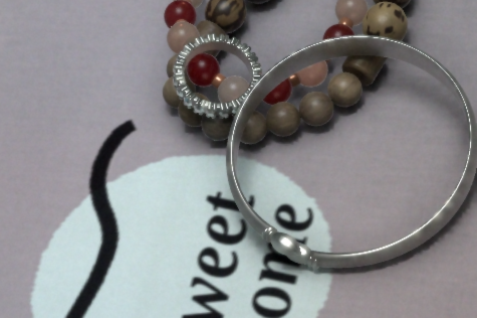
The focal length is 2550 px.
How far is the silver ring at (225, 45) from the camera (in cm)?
64.5
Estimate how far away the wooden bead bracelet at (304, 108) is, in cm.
61.4
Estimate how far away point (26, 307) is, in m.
0.596
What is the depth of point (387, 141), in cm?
60.1
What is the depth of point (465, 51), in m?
0.613
